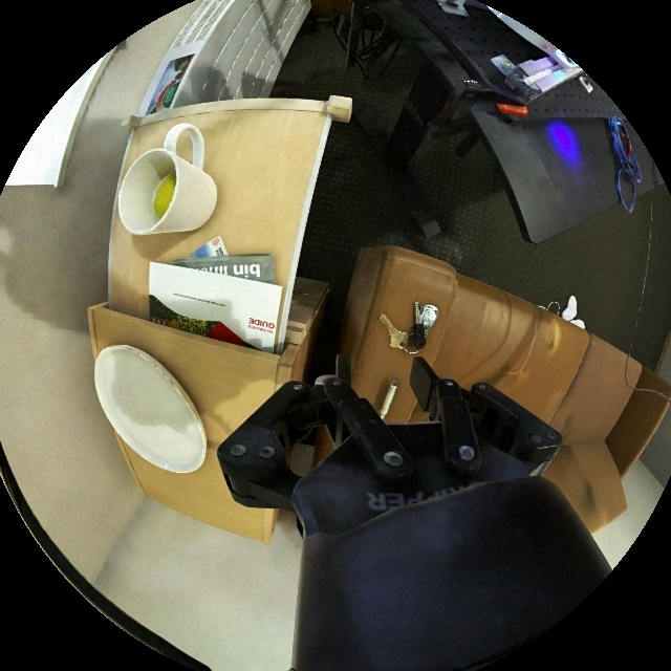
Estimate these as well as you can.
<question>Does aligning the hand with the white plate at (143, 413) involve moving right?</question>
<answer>no</answer>
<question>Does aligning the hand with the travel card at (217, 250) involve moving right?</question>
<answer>no</answer>
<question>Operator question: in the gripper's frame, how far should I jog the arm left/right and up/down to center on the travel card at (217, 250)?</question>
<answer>left by 185 mm / up by 87 mm</answer>
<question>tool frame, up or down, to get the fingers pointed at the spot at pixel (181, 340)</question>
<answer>down</answer>
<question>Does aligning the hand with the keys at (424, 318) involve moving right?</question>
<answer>yes</answer>
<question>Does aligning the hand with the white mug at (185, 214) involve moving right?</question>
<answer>no</answer>
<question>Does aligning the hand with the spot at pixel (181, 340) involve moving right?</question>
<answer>no</answer>
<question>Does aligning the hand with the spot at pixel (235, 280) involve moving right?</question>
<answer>no</answer>
